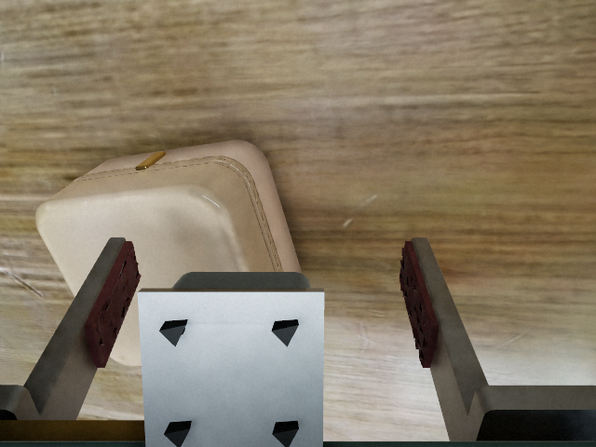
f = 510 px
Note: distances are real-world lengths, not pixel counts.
direct distance point (503, 393)–point (145, 313) - 74mm
camera-to-point (548, 250) distance - 218mm
measured depth of point (503, 393) - 105mm
